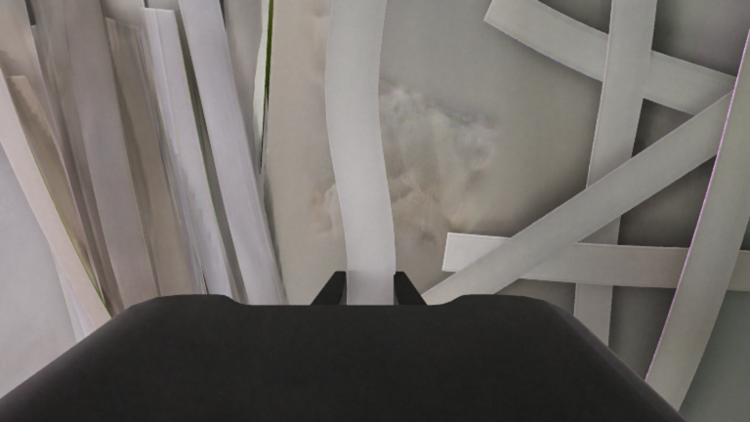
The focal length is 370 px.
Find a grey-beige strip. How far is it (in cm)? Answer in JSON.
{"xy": [126, 56], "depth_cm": 17.9}
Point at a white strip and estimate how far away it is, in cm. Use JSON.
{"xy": [370, 276], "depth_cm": 13.8}
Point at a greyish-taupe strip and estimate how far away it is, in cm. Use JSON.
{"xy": [84, 56], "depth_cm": 17.8}
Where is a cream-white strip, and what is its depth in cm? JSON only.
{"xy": [39, 200], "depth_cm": 17.9}
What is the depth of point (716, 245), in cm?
16.4
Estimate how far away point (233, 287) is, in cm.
19.5
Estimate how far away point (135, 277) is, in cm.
18.6
